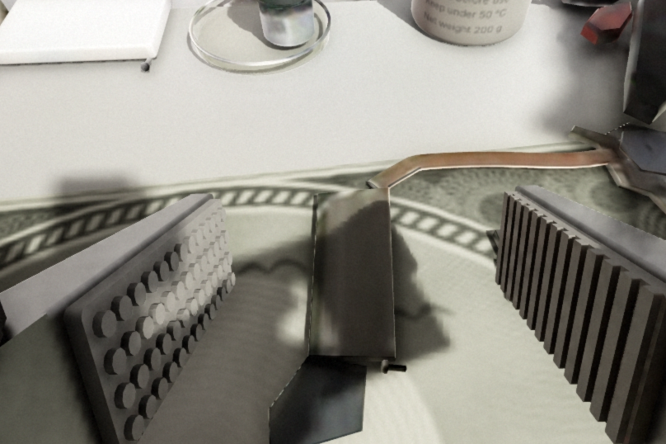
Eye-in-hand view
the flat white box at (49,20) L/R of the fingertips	left
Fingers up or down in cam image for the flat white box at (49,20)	up
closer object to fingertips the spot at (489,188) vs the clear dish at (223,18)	the spot at (489,188)
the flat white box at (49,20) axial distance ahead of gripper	14 centimetres
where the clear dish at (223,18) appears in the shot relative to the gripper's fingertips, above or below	above
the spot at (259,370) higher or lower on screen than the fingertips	lower
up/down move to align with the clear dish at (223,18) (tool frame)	up: 7 centimetres
